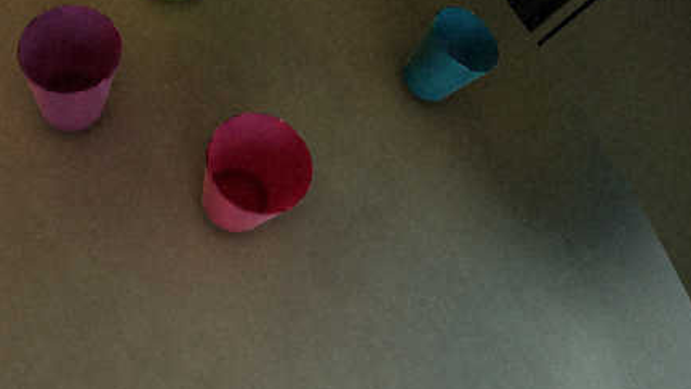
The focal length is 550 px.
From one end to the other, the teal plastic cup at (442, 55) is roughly 4.0 inches.
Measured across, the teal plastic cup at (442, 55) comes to 2.7 inches.
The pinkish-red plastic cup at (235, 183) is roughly 3.3 inches across.
